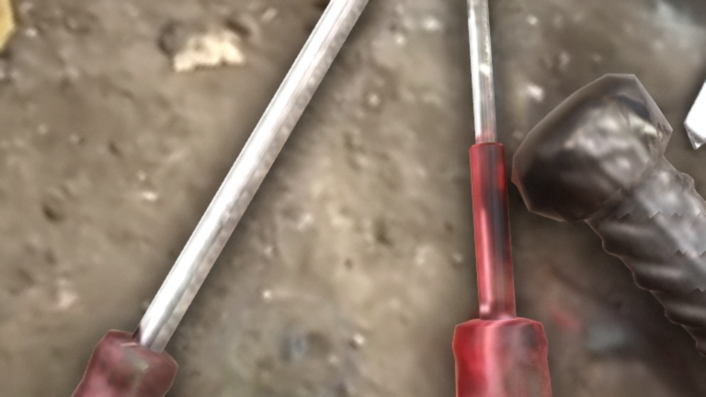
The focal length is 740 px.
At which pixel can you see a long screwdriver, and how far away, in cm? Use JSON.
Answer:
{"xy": [125, 364], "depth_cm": 19.8}

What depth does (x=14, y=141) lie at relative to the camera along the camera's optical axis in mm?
229

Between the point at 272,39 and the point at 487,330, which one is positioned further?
the point at 272,39

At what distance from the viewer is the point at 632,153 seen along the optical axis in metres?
0.182

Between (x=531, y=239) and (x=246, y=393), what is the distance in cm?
9.6

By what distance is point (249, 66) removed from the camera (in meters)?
0.229

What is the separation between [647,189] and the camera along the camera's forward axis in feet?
0.614

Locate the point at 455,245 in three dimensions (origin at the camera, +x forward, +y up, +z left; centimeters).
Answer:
(22.1, -1.4, -3.1)

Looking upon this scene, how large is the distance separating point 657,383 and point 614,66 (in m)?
0.094

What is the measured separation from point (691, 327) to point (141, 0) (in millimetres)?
186

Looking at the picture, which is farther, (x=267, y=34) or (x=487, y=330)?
(x=267, y=34)

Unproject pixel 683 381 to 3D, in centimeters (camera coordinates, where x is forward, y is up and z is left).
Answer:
(21.5, -5.3, -9.6)

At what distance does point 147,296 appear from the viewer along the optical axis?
0.224m

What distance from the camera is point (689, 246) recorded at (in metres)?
0.186

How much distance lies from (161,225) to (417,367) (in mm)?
88

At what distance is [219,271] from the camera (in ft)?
0.735

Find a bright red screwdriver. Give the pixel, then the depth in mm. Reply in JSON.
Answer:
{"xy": [516, 352], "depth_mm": 192}

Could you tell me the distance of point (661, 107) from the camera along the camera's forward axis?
222 millimetres
